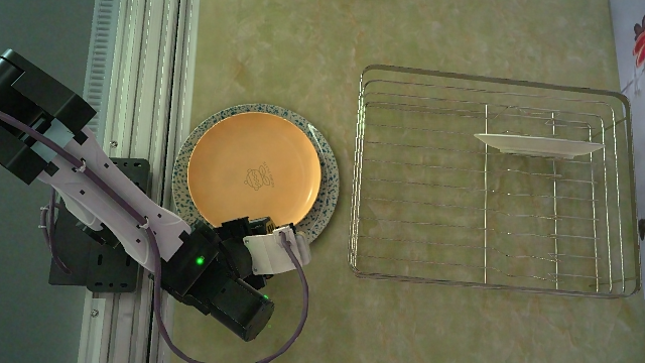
The depth of the silver wire dish rack at column 490, row 286 is 0.924 metres.
In camera coordinates, the small plate at column 581, row 148 has a depth of 0.931 metres.
In camera coordinates, the surface at column 219, row 317 has a depth of 0.814 metres.
The estimated distance from the silver wire dish rack at column 490, row 286 to the small plate at column 581, row 148 is 0.223 metres.
Measured from the camera, the surface at column 433, row 142 is 1.093 metres away.
Between the surface at column 480, row 306 and the surface at column 189, row 296, the object deeper in the scene is the surface at column 480, row 306.
